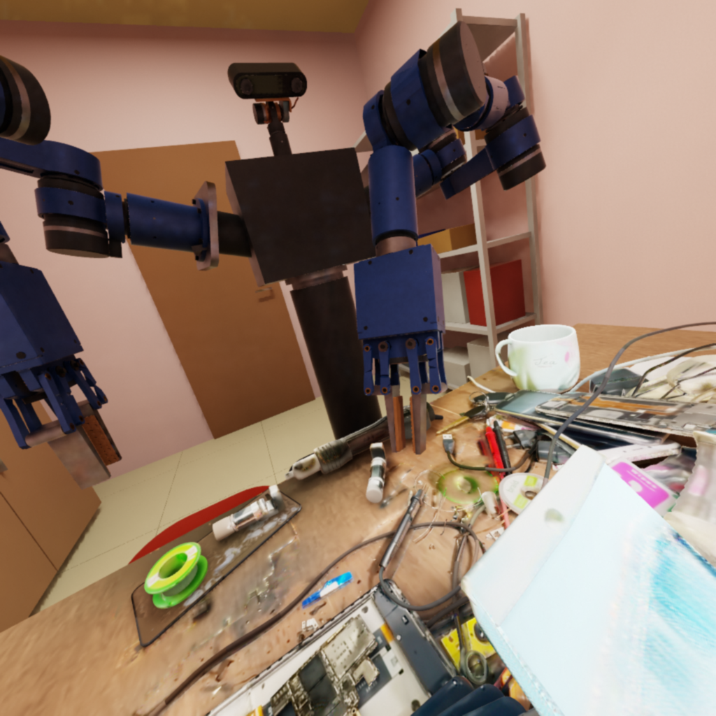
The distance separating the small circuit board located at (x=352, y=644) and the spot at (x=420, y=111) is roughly 0.423 m.
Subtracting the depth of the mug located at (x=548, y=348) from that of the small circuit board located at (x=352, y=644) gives -0.213 m.
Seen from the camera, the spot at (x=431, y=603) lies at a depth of 0.205 m.
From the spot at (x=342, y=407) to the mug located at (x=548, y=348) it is 0.526 m.
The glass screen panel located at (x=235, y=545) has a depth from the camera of 0.306 m.
